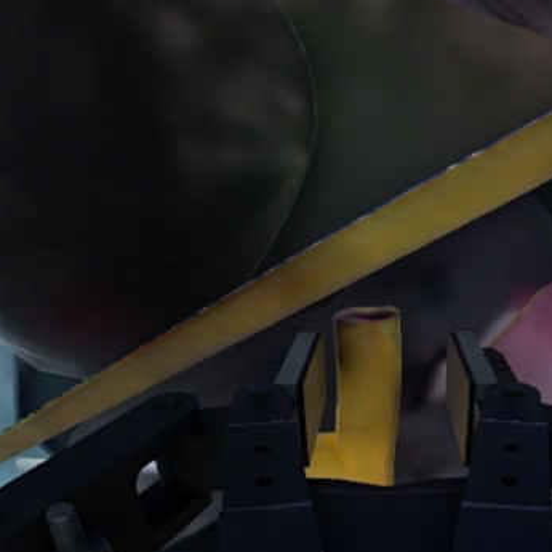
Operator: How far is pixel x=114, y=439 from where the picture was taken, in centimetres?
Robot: 9.9
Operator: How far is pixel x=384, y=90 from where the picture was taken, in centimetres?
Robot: 15.6
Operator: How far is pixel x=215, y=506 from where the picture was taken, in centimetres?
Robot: 19.4
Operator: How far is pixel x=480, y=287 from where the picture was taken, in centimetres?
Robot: 14.8
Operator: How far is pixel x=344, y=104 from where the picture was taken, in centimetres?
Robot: 16.0
